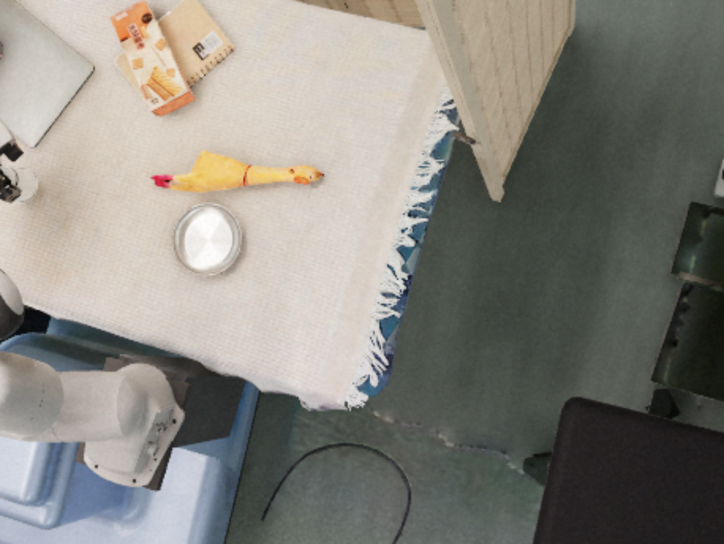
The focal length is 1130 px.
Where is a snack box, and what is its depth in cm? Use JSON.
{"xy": [146, 54], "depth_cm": 215.8}
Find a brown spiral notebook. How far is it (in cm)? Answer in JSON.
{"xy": [203, 43], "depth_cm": 218.3}
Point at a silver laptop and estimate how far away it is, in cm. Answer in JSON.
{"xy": [22, 90], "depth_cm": 227.0}
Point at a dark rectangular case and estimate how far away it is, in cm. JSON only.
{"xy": [701, 350], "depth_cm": 249.1}
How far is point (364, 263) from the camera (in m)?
2.050
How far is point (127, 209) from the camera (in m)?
2.187
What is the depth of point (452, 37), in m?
1.310
